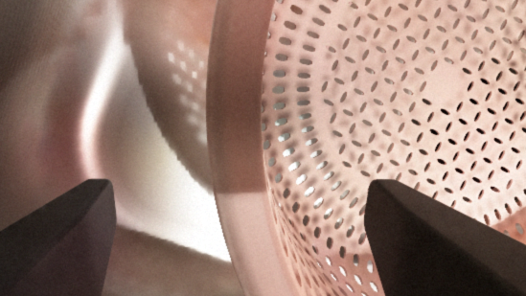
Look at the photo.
forward TCP travel left to the surface at (121, 211) (cm) = 11
gap fingertips the surface at (431, 2) (cm) = 19
tool-frame planar TCP move to the surface at (121, 211) (cm) = left 6 and down 8
